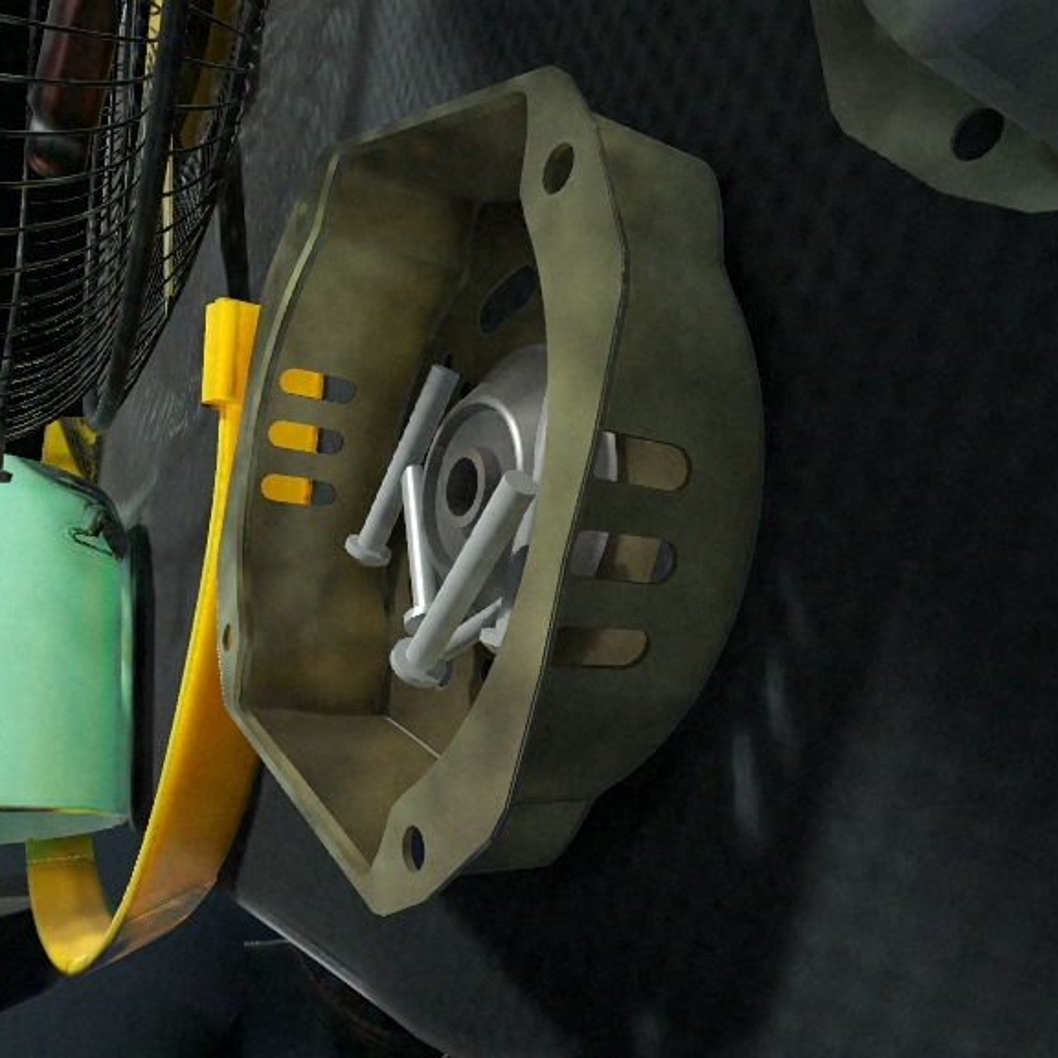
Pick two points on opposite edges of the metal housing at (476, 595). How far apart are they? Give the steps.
Real span ≈ 8.1 cm
Endpoints: (423, 903), (568, 73)
Span in the image = √((568 − 423)² + (903 − 73)²) = 843 px
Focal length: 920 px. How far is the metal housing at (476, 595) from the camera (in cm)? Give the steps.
Depth = focal length × real span / span in the image = 920 × 8.1 / 843 = 8.8 cm
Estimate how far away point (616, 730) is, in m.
0.099
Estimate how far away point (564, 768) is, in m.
0.102
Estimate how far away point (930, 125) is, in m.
0.085
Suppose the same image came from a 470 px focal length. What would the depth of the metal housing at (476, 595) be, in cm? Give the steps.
Depth = focal length × real span / span in the image = 470 × 8.1 / 843 = 4.5 cm
